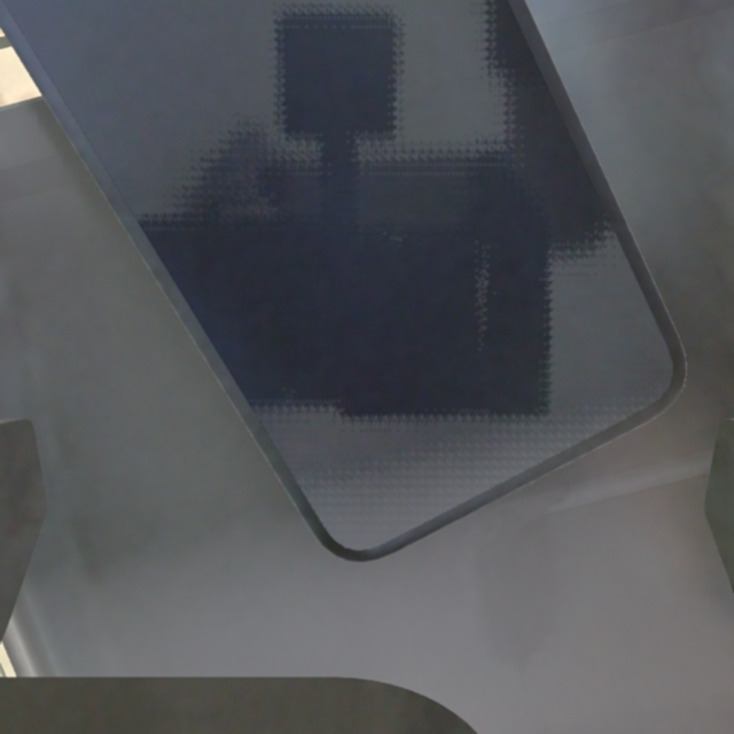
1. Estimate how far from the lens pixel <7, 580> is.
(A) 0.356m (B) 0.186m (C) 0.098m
C
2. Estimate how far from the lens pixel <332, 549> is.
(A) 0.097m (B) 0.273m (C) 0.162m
C
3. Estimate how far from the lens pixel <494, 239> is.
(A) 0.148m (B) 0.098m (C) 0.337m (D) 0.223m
A
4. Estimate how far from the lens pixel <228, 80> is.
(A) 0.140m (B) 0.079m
A
